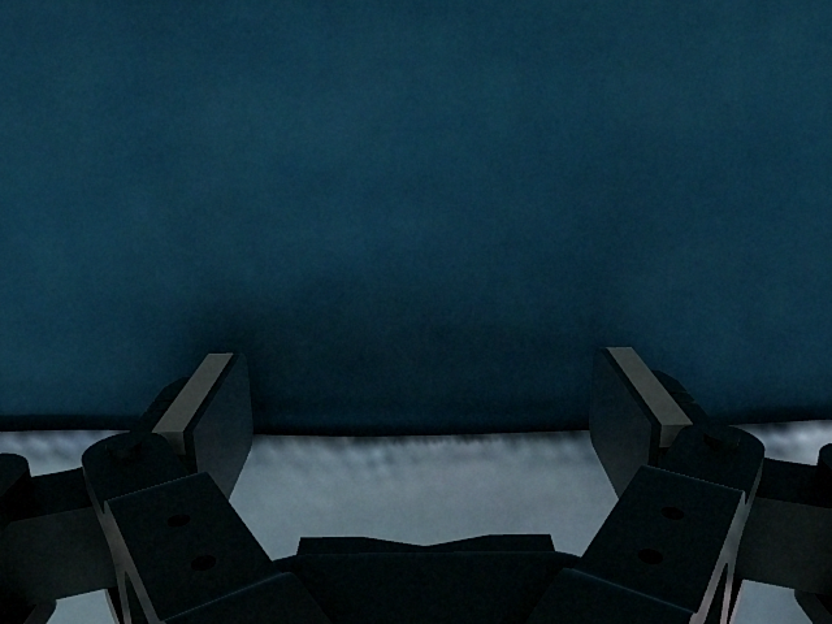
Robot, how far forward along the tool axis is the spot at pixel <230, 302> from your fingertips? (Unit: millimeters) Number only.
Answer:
7
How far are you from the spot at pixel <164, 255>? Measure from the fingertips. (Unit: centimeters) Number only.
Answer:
6.1
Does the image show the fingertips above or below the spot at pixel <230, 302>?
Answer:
below
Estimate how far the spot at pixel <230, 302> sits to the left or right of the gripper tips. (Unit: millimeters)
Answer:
left: 41
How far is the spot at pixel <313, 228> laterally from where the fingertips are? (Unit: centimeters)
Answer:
left: 2.2
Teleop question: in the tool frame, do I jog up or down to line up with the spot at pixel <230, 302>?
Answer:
up
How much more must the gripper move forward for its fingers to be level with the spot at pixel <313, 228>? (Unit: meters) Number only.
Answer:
0.007
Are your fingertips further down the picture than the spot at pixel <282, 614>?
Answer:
no
